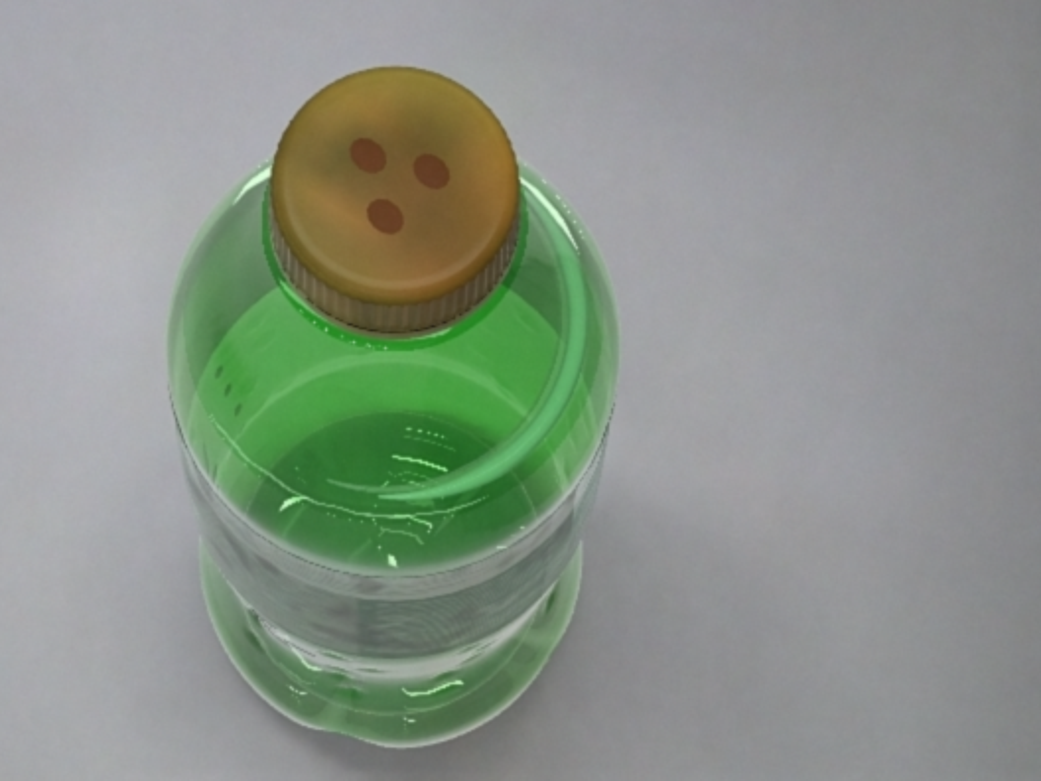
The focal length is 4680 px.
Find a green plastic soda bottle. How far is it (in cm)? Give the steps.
Position in the image: (415, 568)
Edge pixels: (177, 447), (605, 454)
Size in the image = √((605 - 177)² + (454 - 447)²) = 428 px
True size ≈ 5.7 cm
Distance from the camera = focal length × true size / size in the image = 4680 × 5.7 / 428 = 62.3 cm
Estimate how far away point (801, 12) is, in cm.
81.8
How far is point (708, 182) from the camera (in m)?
0.811
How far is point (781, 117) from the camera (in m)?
0.814
